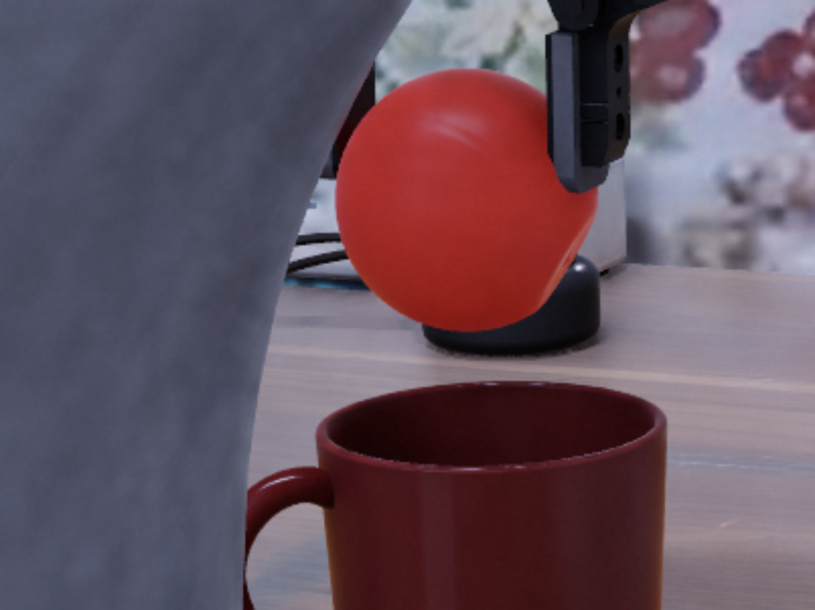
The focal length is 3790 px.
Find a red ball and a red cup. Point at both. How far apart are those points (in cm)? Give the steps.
Red ball: pixel (436, 187), depth: about 86.7 cm
Red cup: pixel (526, 525), depth: about 87.9 cm
Offset in the image plane: about 8.0 cm
Depth offset = 87.9 - 86.7 = 1.2 cm
Straight-line distance = sqrt(offset in the image plane^2 + depth offset^2) = sqrt(8.0^2 + 1.2^2) = 8.1 cm
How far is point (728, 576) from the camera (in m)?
1.066
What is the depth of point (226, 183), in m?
0.333
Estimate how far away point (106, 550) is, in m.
0.341
